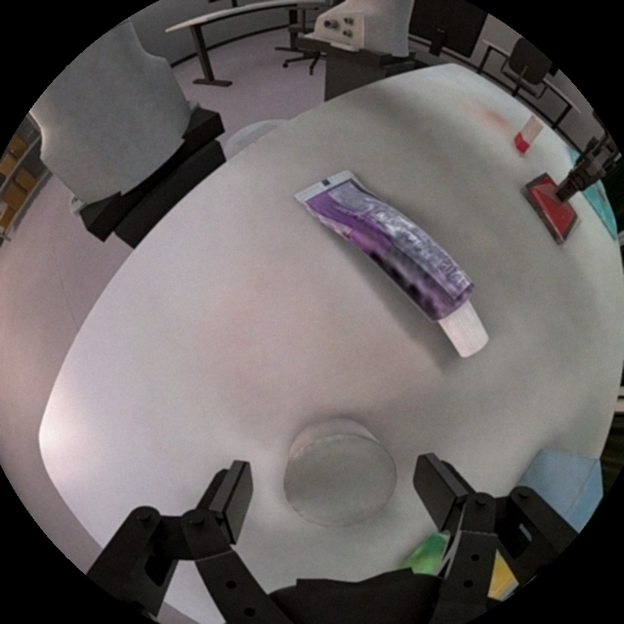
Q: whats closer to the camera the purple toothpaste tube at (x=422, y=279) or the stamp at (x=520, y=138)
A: purple toothpaste tube
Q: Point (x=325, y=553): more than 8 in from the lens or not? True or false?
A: False
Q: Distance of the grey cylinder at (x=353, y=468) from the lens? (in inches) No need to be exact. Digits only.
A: 4
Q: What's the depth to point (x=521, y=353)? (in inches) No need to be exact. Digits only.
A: 6
